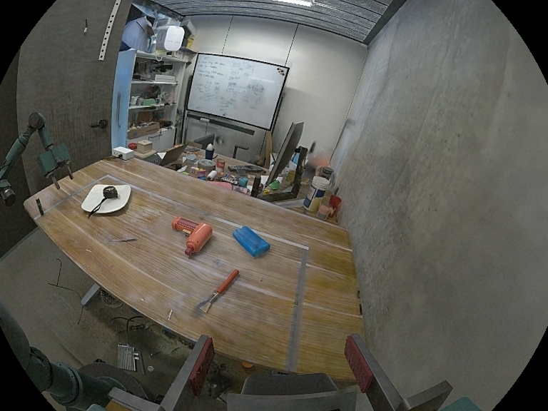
1. Where along the depth axis is the black tape measure at (x=109, y=190), counting from the camera?
0.662 m
2. Is the distance from the camera to the laptop at (x=154, y=158) greater than the distance to the spot at (x=215, y=293)?
yes
3. I'd like the distance from the camera to the orange toy drill at (x=196, y=241).
0.601 m
4. In terms of distance from the camera, does the spot at (x=304, y=313) exceed the wipes canister at (x=319, y=189)?
no
5. Please verify whether the lens is less than 3 m from the spot at (x=210, y=164).
yes
6. Depth-wise, which is further back, the spot at (x=227, y=166) or the spot at (x=82, y=253)?
the spot at (x=227, y=166)
